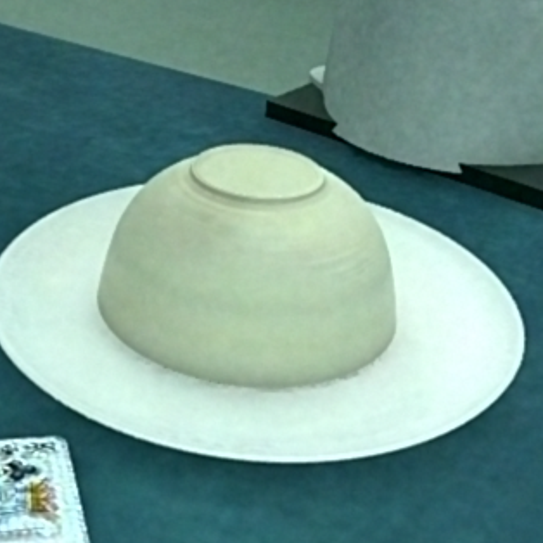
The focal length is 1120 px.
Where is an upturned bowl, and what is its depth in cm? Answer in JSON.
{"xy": [282, 242], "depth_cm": 38.4}
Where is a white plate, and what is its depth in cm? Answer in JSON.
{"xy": [452, 291], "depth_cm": 44.8}
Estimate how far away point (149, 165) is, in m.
0.58
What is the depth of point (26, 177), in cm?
56.0
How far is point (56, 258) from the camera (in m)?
0.46
